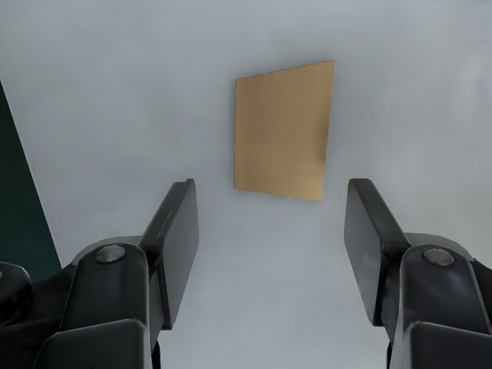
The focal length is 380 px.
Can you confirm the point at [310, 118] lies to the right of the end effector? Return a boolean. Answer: true
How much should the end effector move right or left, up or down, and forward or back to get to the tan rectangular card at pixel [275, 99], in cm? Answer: 0.1 centimeters to the right, then 2.8 centimeters up, then 2.4 centimeters forward
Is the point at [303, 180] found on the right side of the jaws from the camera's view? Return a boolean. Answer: true
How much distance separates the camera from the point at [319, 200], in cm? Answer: 14.2 centimeters
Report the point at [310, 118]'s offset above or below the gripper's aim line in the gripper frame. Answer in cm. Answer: 2.2 centimeters up
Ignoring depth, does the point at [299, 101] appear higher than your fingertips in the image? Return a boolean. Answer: true
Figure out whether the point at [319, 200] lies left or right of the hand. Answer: right
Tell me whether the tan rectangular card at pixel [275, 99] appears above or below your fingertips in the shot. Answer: above
